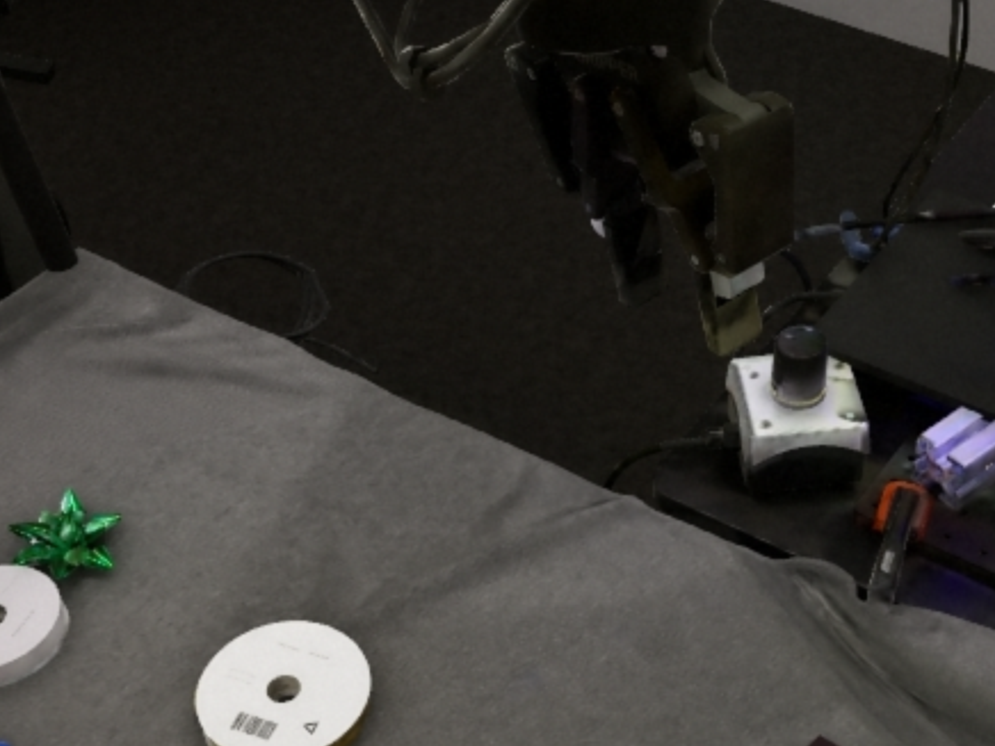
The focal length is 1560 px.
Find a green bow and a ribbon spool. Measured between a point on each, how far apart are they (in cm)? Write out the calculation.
Green bow: at (65, 555), depth ≈ 99.2 cm
Ribbon spool: at (320, 687), depth ≈ 90.6 cm
Offset in the image plane ≈ 19.8 cm
Depth offset = 99.2 - 90.6 = 8.6 cm
Total distance = √(offset in the image plane² + depth offset²) = √(19.8² + 8.6²) = 21.6 cm
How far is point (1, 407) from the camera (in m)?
1.094
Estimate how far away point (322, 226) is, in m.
2.415
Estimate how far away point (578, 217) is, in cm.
243.2
